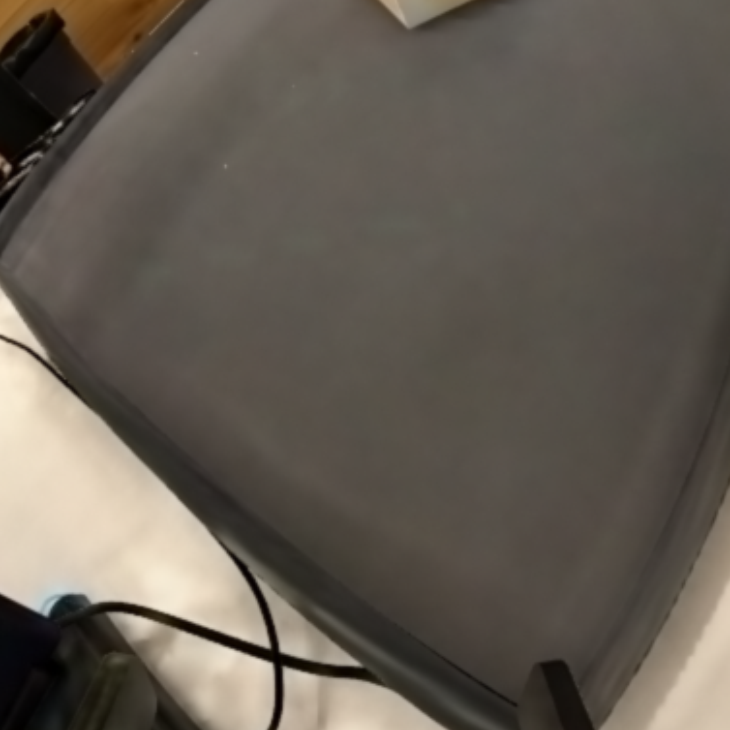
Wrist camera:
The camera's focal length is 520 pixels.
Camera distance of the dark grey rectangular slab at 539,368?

approximately 8 inches

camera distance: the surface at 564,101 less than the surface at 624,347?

no

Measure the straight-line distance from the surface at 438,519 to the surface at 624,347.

approximately 4 inches

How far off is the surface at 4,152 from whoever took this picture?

approximately 30 inches

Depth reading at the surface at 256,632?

approximately 8 inches

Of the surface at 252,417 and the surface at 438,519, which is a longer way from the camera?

the surface at 252,417

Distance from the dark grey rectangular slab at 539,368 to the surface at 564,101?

approximately 6 inches

